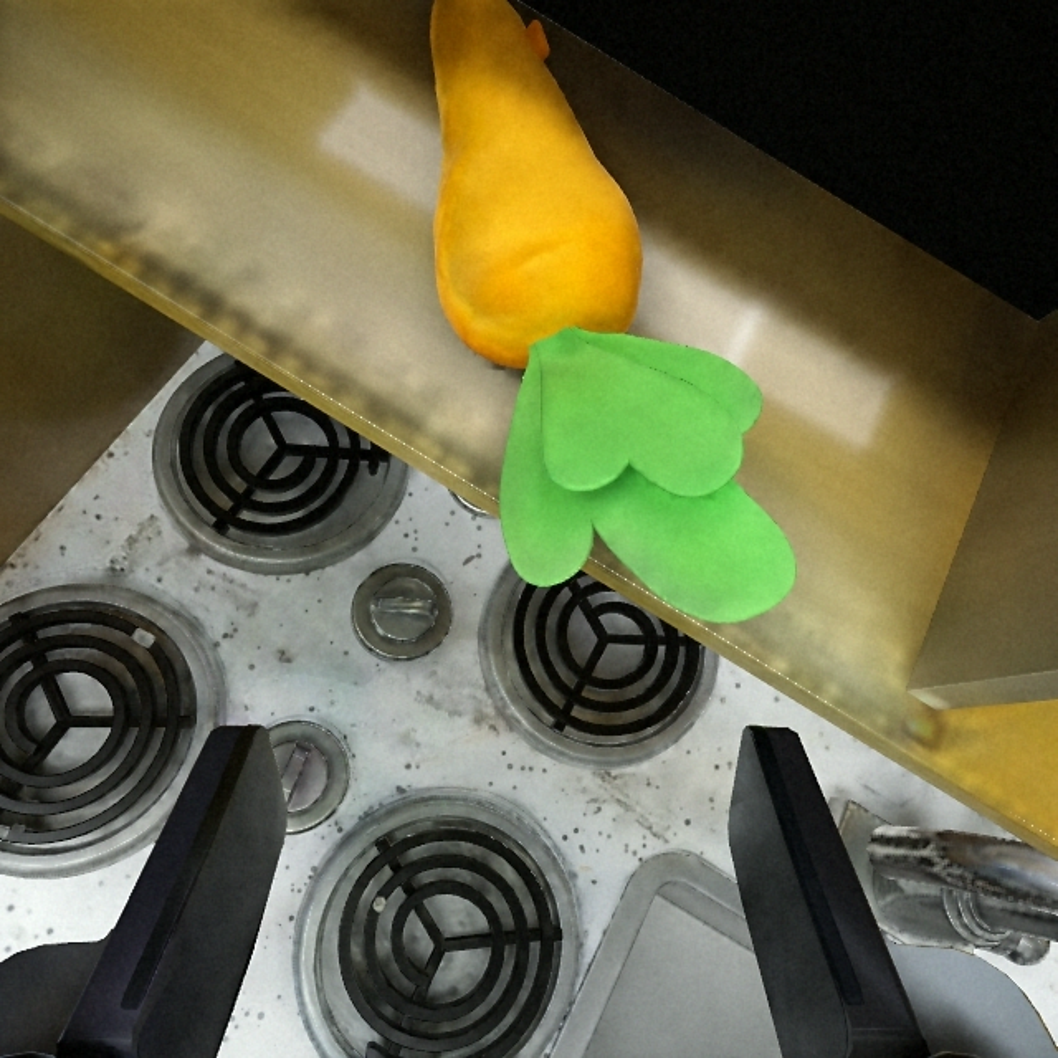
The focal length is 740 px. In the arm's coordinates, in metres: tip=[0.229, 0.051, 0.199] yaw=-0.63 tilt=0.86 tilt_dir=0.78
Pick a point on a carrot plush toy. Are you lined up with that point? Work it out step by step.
Carrot plush toy: at (577, 262)
Going straight down, the gripper lands at: (418, 756)
Gap right in the picture ≈ 0.014 m
Gap up in the picture ≈ 0.089 m
Picture right, in the arm's axes = (cos(yaw), sin(yaw)) = (cos(-0.63), sin(-0.63)) = (0.808, -0.589)
Picture up, in the arm's axes = (-sin(yaw), cos(yaw)) = (0.589, 0.808)
Move = gap right × picture right + gap up × picture up = 0.014 × (0.808, -0.589) + 0.089 × (0.589, 0.808) = (0.064, 0.064) m
New position = tip + move = (0.229, 0.051) + (0.064, 0.064) = (0.293, 0.115) m
Distance to move = √(0.064² + 0.064²) = 0.091 m
Lined up (within 0.02 m)? 0.091 ≥ 0.02, so no
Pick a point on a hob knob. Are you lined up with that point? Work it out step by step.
Hob knob: at (412, 610)
Going straight down, the gripper lands at: (418, 756)
Gap right in the picture ≈ -0.007 m
Gap up in the picture ≈ 0.070 m
Picture right, in the arm's axes = (cos(yaw), sin(yaw)) = (cos(-0.63), sin(-0.63)) = (0.808, -0.589)
Picture up, in the arm's axes = (-sin(yaw), cos(yaw)) = (0.589, 0.808)
Move = gap right × picture right + gap up × picture up = -0.007 × (0.808, -0.589) + 0.070 × (0.589, 0.808) = (0.036, 0.061) m
New position = tip + move = (0.229, 0.051) + (0.036, 0.061) = (0.265, 0.112) m
Distance to move = √(0.036² + 0.061²) = 0.071 m
Lined up (within 0.02 m)? 0.071 ≥ 0.02, so no
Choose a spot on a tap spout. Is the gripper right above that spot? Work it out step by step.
Tap spout: at (1029, 895)
Going straight down, the gripper lands at: (418, 756)
Gap right in the picture ≈ 0.181 m
Gap up in the picture ≈ -0.041 m
Picture right, in the arm's axes = (cos(yaw), sin(yaw)) = (cos(-0.63), sin(-0.63)) = (0.808, -0.589)
Picture up, in the arm's axes = (-sin(yaw), cos(yaw)) = (0.589, 0.808)
Move = gap right × picture right + gap up × picture up = 0.181 × (0.808, -0.589) + (-0.041) × (0.589, 0.808) = (0.122, -0.140) m
New position = tip + move = (0.229, 0.051) + (0.122, -0.140) = (0.351, -0.089) m
Distance to move = √(0.122² + (-0.140)²) = 0.186 m
Lined up (within 0.02 m)? 0.186 ≥ 0.02, so no
